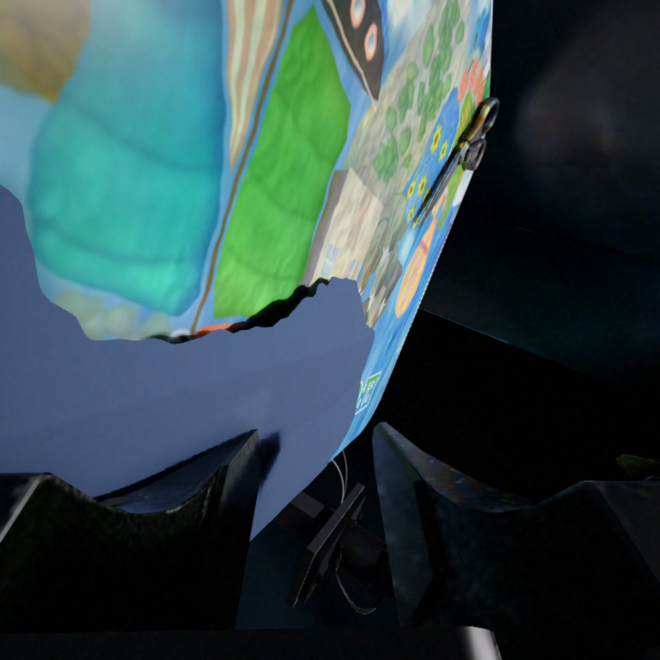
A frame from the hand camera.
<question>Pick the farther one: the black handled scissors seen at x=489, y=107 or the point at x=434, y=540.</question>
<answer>black handled scissors seen at x=489, y=107</answer>
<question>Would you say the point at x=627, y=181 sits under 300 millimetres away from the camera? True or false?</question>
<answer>False.</answer>
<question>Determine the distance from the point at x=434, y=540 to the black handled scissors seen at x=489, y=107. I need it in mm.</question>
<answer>372</answer>
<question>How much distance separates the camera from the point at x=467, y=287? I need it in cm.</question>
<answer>71.6</answer>
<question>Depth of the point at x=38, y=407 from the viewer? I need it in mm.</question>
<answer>61</answer>
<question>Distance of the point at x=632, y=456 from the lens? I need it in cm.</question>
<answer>48.3</answer>
